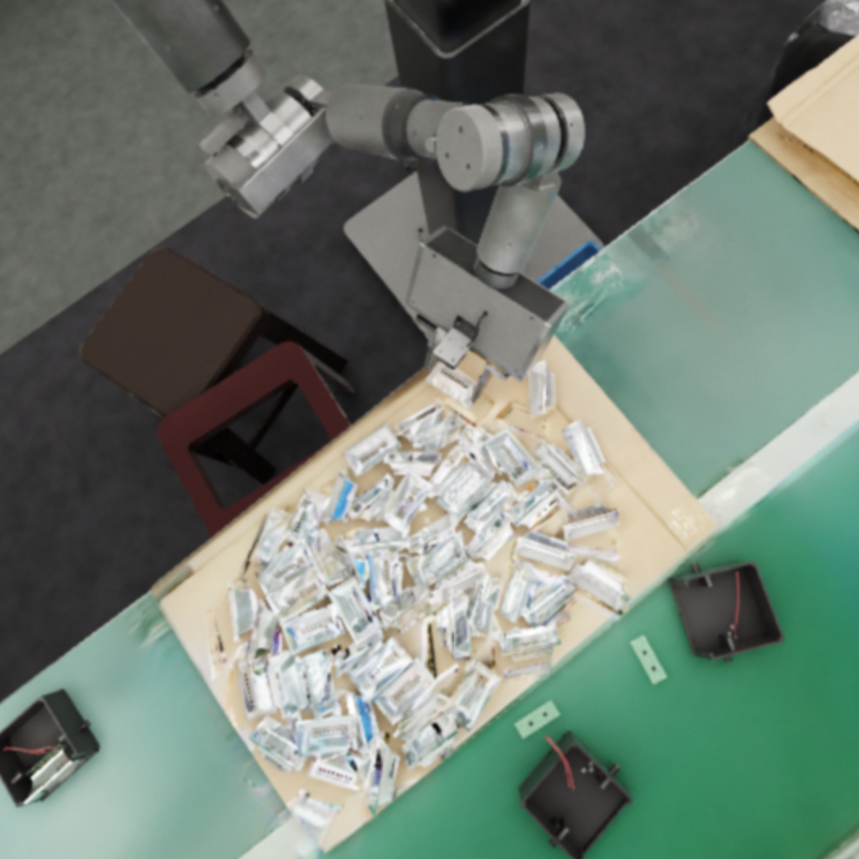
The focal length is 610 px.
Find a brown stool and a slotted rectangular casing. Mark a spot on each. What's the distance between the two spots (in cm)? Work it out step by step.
Brown stool: pixel (203, 334), depth ≈ 115.6 cm
Slotted rectangular casing: pixel (354, 770), depth ≈ 63.9 cm
Offset in the image plane ≈ 61.7 cm
Depth offset = 115.6 - 63.9 = 51.7 cm
Total distance = √(offset in the image plane² + depth offset²) = √(61.7² + 51.7²) = 80.5 cm
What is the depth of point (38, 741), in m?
0.693
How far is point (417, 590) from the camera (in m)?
0.686
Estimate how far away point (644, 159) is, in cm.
160.2
